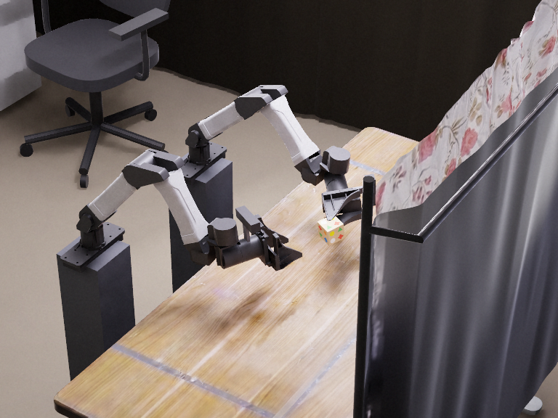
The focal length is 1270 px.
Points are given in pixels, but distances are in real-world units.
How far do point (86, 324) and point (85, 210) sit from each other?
36.3cm

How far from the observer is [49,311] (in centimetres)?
455.6

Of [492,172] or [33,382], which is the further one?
[33,382]

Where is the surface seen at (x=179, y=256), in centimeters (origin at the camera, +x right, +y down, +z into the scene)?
(-30.8, 14.7, 391.2)

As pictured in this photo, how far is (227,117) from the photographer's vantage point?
3549 mm

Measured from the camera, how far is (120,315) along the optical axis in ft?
11.514

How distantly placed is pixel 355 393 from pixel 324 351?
72.6 cm

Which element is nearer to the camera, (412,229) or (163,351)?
(412,229)

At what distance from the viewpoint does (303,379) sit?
118.11 inches

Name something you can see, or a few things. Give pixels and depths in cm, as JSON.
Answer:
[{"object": "puzzle cube", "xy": [333, 228], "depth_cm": 322.3}]

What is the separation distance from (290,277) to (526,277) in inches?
25.66

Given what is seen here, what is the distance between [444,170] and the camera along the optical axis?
2.483 metres

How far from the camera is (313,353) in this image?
307.5 centimetres

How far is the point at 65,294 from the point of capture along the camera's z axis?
11.368ft

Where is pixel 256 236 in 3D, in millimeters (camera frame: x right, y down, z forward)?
(-55, 70, 3150)

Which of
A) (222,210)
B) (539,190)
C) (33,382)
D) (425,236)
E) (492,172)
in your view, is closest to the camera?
(425,236)

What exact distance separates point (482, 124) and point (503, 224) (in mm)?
224

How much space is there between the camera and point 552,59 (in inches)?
117.04
